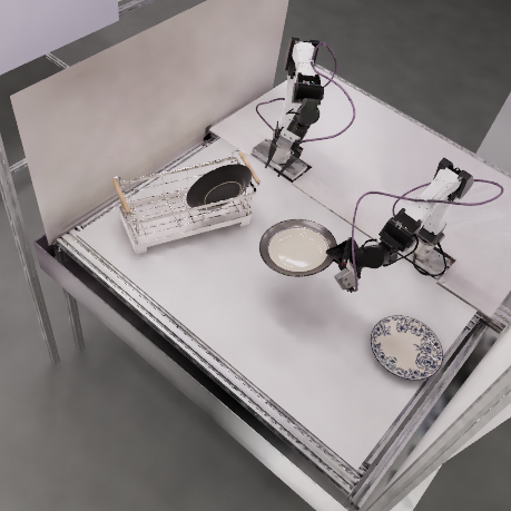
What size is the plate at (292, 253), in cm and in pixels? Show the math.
Physical size: about 20.1 cm
Edges: (259, 248), (328, 248)
Size in the image = 328 - 259 = 69 px
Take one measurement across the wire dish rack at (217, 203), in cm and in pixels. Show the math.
Physical size: about 45.0 cm
Edges: (122, 211), (257, 176)
Size in the image = sqrt((257 - 122)^2 + (211 - 176)^2) = 139 px
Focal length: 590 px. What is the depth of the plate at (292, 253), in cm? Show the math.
Distance from the camera = focal length * physical size / size in the image = 590 * 20.1 / 69 = 171.9 cm
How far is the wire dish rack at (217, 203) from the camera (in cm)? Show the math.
Distance from the camera = focal length * physical size / size in the image = 590 * 45.0 / 139 = 191.0 cm
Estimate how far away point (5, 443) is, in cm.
224.6
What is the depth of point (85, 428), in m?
2.32
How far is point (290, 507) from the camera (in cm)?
222.2
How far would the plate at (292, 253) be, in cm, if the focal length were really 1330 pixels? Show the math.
Distance from the camera = focal length * physical size / size in the image = 1330 * 20.1 / 69 = 387.4 cm
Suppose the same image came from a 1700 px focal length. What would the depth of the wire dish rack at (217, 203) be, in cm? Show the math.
Distance from the camera = focal length * physical size / size in the image = 1700 * 45.0 / 139 = 550.4 cm
